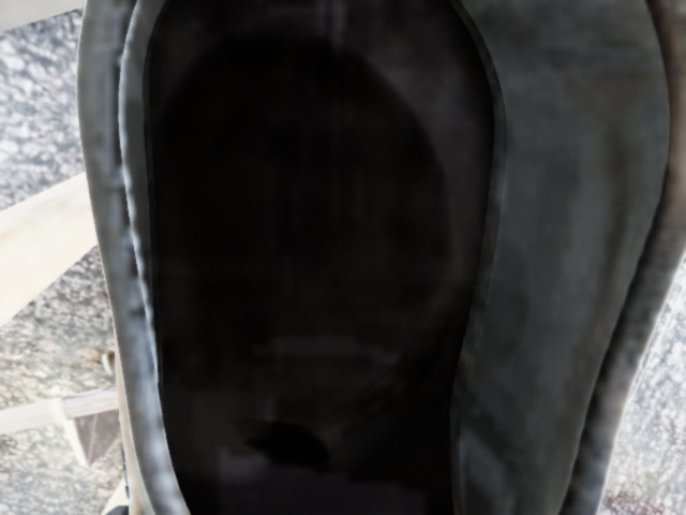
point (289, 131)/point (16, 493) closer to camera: point (289, 131)
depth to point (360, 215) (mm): 106
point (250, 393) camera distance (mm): 123
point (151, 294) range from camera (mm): 106
